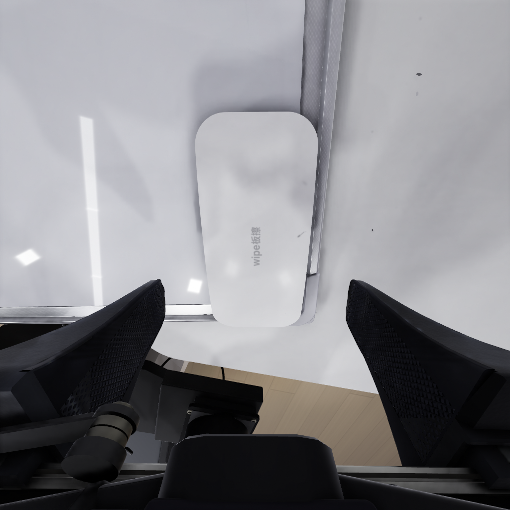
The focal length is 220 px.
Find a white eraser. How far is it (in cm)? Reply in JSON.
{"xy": [265, 222], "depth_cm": 11.8}
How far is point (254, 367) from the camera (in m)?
0.23
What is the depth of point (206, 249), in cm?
12.7
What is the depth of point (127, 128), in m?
0.13
